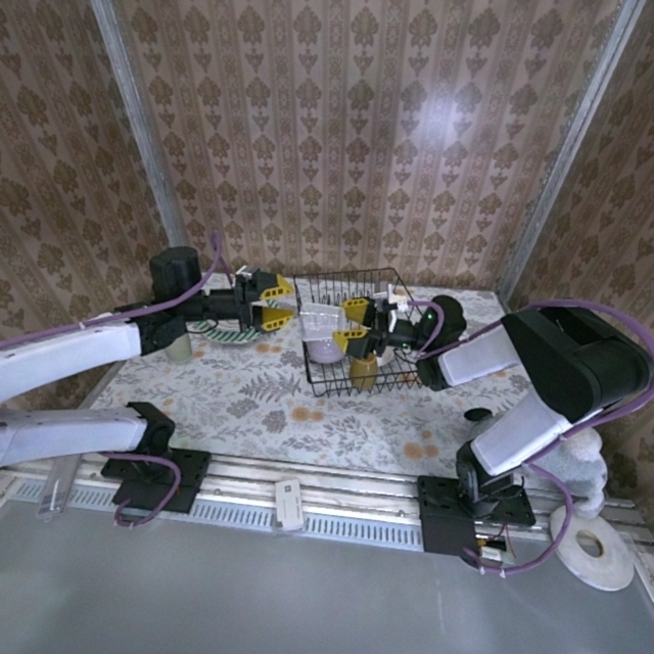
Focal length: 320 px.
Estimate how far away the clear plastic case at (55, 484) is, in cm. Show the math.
True size ≈ 5.3 cm
Endpoints: (46, 481), (71, 491)
Size in pixels = √((71 - 46)² + (491 - 481)²) = 27 px
Distance from the camera = focal length · true size / size in pixels = 320 · 5.3 / 27 = 62.8 cm
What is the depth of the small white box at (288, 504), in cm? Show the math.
True size ≈ 4.8 cm
Endpoints: (276, 506), (302, 503)
Size in pixels = √((302 - 276)² + (506 - 503)²) = 26 px
Distance from the camera = focal length · true size / size in pixels = 320 · 4.8 / 26 = 59.1 cm
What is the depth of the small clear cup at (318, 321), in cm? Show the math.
True size ≈ 9.0 cm
Endpoints: (299, 321), (345, 321)
Size in pixels = 345 - 299 = 46 px
Distance from the camera = focal length · true size / size in pixels = 320 · 9.0 / 46 = 62.6 cm
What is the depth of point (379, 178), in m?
0.999
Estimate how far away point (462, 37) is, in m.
0.772
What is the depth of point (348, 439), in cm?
71.3
